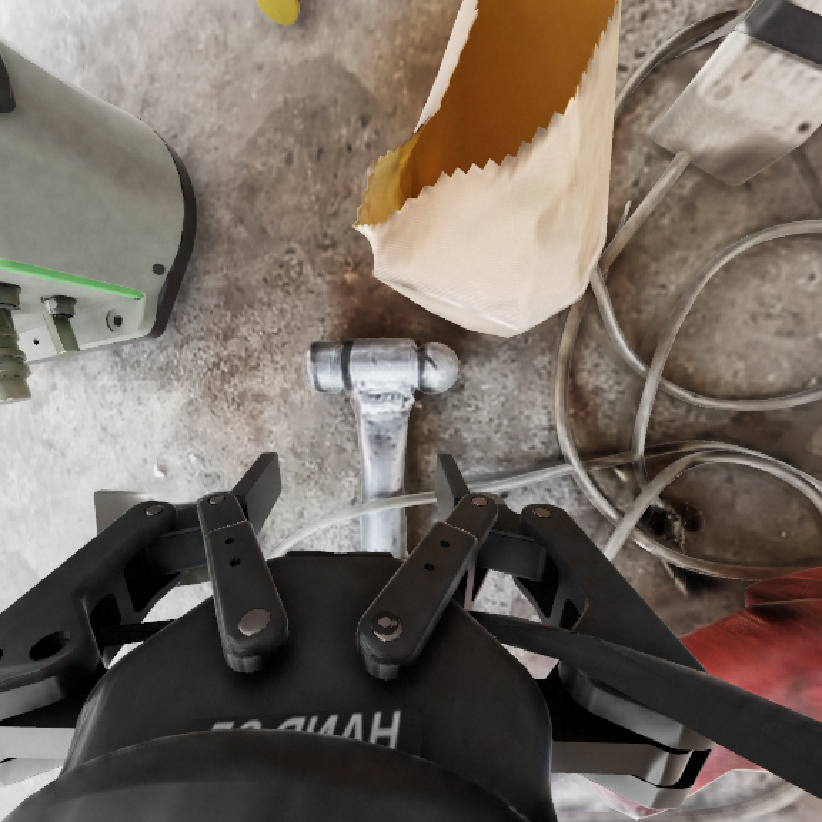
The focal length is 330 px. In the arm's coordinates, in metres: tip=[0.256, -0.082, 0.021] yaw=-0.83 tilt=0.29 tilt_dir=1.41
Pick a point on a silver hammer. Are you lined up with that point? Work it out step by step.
Silver hammer: pixel (373, 391)
Spot straight below the gripper: (376, 445)
Error right in the image ≈ -0.002 m
Error up in the image ≈ 0.034 m
Image right, in the arm's axes = (cos(yaw), sin(yaw)) = (cos(-0.83), sin(-0.83)) = (0.675, -0.738)
Image up, in the arm's axes = (-sin(yaw), cos(yaw)) = (0.738, 0.675)
Move = error right · image right + error up · image up = -0.002 · (0.675, -0.738) + 0.034 · (0.738, 0.675) = (0.024, 0.024) m
Target = tip + move = (0.256, -0.082) + (0.024, 0.024) = (0.280, -0.058) m
Length of the move = √(0.024² + 0.024²) = 0.034 m
Lined up (within 0.02 m)? 0.034 ≥ 0.02, so no
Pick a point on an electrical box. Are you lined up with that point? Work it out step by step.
Electrical box: pixel (782, 74)
Spot straight below the gripper: (376, 445)
Error right in the image ≈ 0.189 m
Error up in the image ≈ 0.180 m
Image right, in the arm's axes = (cos(yaw), sin(yaw)) = (cos(-0.83), sin(-0.83)) = (0.675, -0.738)
Image up, in the arm's axes = (-sin(yaw), cos(yaw)) = (0.738, 0.675)
Move = error right · image right + error up · image up = 0.189 · (0.675, -0.738) + 0.180 · (0.738, 0.675) = (0.260, -0.018) m
Target = tip + move = (0.256, -0.082) + (0.260, -0.018) = (0.516, -0.100) m
Length of the move = √(0.260² + (-0.018)²) = 0.261 m
Lined up (within 0.02 m)? 0.261 ≥ 0.02, so no
